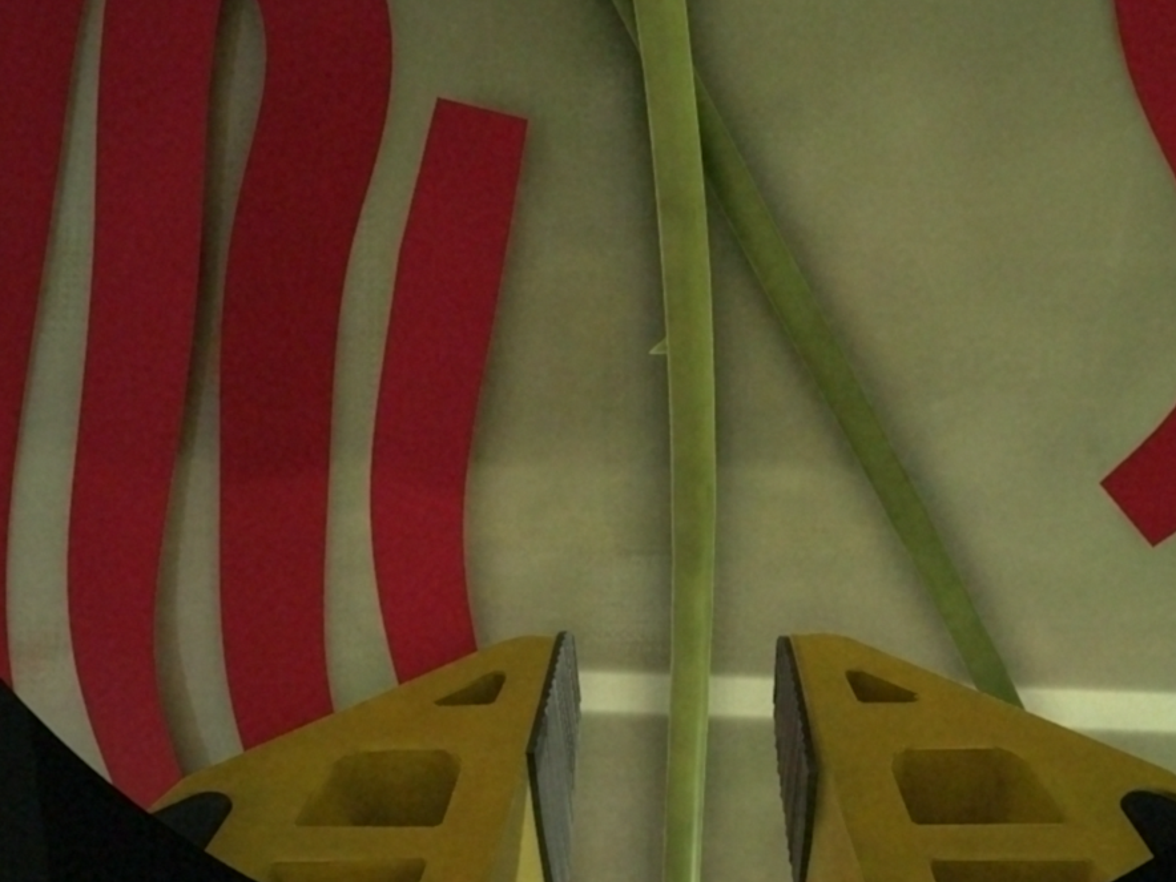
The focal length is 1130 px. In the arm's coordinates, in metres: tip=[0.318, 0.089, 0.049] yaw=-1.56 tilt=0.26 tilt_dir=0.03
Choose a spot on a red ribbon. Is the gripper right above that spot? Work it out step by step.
Red ribbon: at (156, 16)
Where the gripper would land: (681, 594)
Error right in the image ≈ -0.051 m
Error up in the image ≈ 0.061 m
Image right, in the arm's axes = (cos(yaw), sin(yaw)) = (cos(-1.56), sin(-1.56)) = (0.011, -1.000)
Image up, in the arm's axes = (-sin(yaw), cos(yaw)) = (1.000, 0.011)
Move = error right * image right + error up * image up = -0.051 * (0.011, -1.000) + 0.061 * (1.000, 0.011) = (0.060, 0.052) m
New position = tip + move = (0.318, 0.089) + (0.060, 0.052) = (0.378, 0.141) m
Length of the move = sqrt(0.060^2 + 0.052^2) = 0.079 m
Lined up (within 0.02 m)? 0.079 >= 0.02, so no
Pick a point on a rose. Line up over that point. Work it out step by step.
Rose: at (687, 709)
Where the gripper would land: (681, 594)
Error right in the image ≈ 0.001 m
Error up in the image ≈ -0.015 m
Image right, in the arm's axes = (cos(yaw), sin(yaw)) = (cos(-1.56), sin(-1.56)) = (0.011, -1.000)
Image up, in the arm's axes = (-sin(yaw), cos(yaw)) = (1.000, 0.011)
Move = error right * image right + error up * image up = 0.001 * (0.011, -1.000) + (-0.015) * (1.000, 0.011) = (-0.015, -0.001) m
New position = tip + move = (0.318, 0.089) + (-0.015, -0.001) = (0.303, 0.088) m
Length of the move = sqrt((-0.015)^2 + (-0.001)^2) = 0.015 m
Lined up before moving (within 0.02 m)? 0.015 < 0.02, so yes
